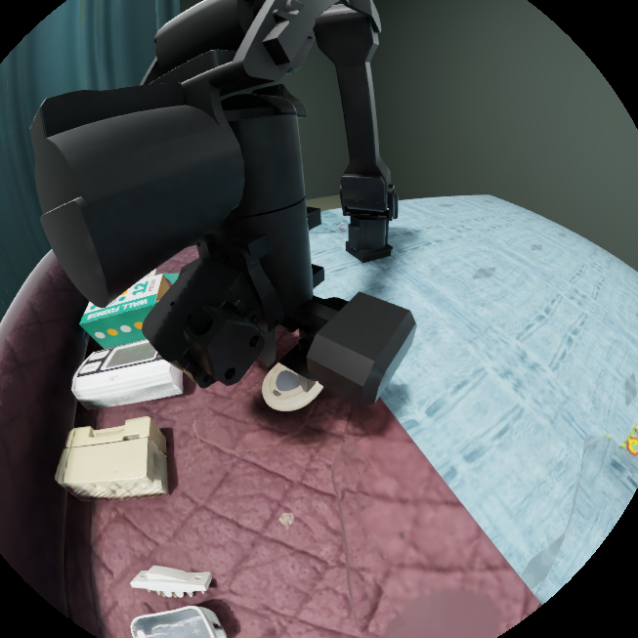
Which is nearer to the camera, would you say: pixel (181, 78) or the beige rectangular block at (137, 459)?
Pixel (181, 78)
whats closer to the camera the small rectangular plate at (170, 580) or the white blood pressure monitor at (155, 380)
The small rectangular plate
what depth is pixel (413, 579) at
(Unit: centimeters)
11.0 cm
